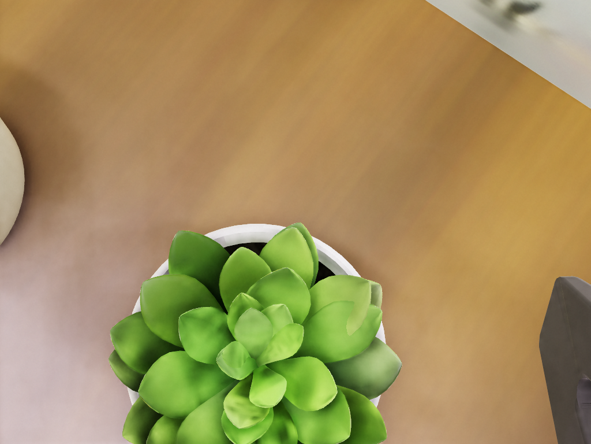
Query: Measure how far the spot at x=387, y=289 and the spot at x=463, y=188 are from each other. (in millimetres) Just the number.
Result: 38
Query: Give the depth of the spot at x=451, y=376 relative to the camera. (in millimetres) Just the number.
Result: 199
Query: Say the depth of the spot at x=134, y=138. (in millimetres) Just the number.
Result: 215
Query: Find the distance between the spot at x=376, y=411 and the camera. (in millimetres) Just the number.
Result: 143
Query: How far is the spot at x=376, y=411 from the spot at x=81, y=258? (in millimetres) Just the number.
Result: 105
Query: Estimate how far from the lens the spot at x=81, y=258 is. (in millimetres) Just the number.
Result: 207
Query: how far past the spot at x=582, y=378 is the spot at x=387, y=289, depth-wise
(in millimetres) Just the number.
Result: 110
